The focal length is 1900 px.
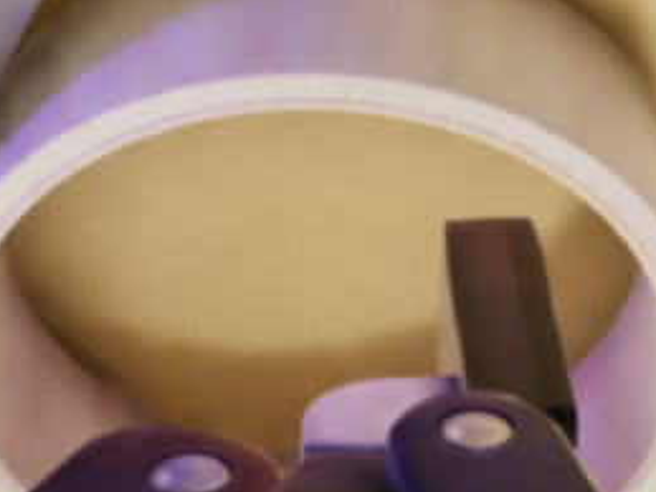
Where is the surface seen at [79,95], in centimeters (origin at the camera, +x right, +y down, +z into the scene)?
(-2.5, -1.5, 18.8)

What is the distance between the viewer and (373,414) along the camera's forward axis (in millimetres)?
136

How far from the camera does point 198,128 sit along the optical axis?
216mm

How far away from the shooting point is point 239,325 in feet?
0.775

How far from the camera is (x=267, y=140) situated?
0.711ft

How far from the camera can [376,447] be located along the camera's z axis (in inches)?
5.18

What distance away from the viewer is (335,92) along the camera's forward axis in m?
0.181

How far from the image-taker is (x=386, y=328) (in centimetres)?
23.6

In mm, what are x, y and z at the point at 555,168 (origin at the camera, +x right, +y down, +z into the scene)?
(22, -8, 186)

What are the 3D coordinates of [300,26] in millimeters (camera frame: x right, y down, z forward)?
(-3, -21, 184)

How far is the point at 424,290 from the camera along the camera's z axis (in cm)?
23.2

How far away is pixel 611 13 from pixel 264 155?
0.140ft

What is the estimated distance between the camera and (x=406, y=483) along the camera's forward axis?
0.388ft

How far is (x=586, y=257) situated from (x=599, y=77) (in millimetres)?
36
